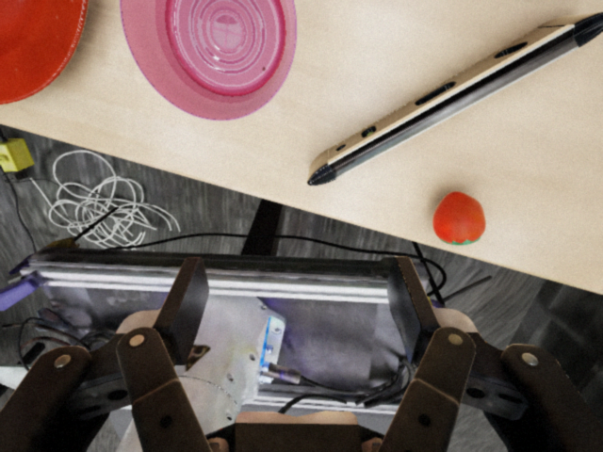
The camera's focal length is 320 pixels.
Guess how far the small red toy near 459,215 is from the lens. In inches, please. About 10.8 inches.
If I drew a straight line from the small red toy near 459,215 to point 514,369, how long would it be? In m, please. About 0.209 meters.
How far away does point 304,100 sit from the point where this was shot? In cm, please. About 27.4 centimeters.
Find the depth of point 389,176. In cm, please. About 30.2 centimeters.
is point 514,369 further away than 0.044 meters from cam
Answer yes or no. Yes.
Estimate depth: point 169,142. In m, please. About 0.301 meters.
